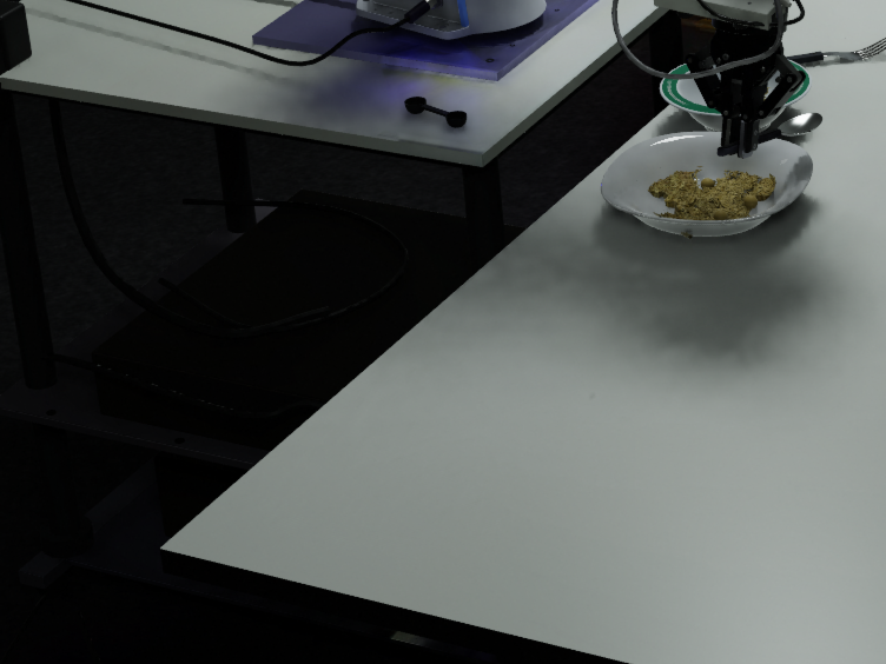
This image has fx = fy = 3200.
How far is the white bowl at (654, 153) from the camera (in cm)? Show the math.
Physical size: about 21.5 cm
Opposite edges: (600, 184), (807, 184)
Size in pixels = 807 - 600 = 207 px
Depth = focal length * physical size / size in pixels = 3200 * 21.5 / 207 = 332.4 cm
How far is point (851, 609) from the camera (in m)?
2.647
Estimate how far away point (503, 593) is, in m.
2.702
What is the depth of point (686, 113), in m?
3.554
